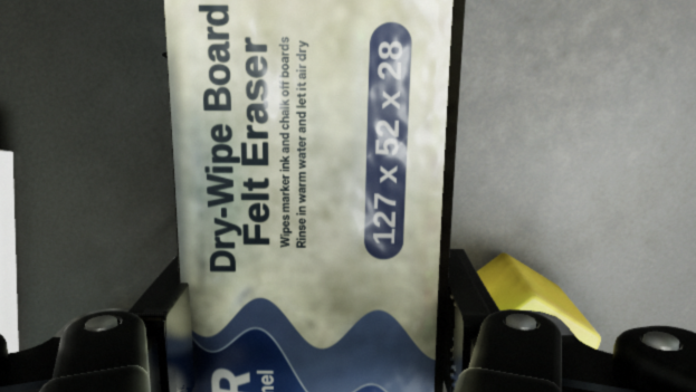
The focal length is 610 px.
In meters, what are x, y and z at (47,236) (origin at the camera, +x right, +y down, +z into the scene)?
(-0.110, 0.015, 0.221)

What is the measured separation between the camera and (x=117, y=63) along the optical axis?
206 millimetres

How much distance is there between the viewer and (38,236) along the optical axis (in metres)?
0.22

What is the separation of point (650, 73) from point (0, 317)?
24.8 centimetres

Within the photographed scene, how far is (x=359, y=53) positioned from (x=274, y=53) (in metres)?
0.01

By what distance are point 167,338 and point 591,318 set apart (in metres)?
0.18

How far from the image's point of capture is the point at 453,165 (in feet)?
0.35

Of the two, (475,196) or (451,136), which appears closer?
(451,136)

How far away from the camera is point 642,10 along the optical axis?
0.655 feet

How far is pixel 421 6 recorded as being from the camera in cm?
10.1

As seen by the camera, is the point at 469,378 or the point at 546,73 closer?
the point at 469,378

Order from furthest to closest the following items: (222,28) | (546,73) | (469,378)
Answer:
(546,73)
(222,28)
(469,378)

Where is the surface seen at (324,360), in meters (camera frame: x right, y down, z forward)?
(-0.005, 0.032, 0.117)

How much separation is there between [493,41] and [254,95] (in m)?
0.12

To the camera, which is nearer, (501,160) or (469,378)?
(469,378)

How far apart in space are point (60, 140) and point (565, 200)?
179 mm

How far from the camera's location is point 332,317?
0.378 feet

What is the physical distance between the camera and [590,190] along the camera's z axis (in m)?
0.21

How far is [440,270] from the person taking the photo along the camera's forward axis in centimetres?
11.3

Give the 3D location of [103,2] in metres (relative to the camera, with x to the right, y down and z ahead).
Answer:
(-0.081, -0.064, 0.201)

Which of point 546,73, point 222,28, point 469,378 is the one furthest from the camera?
point 546,73

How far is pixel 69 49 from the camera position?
0.20 m

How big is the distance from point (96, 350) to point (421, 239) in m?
0.06
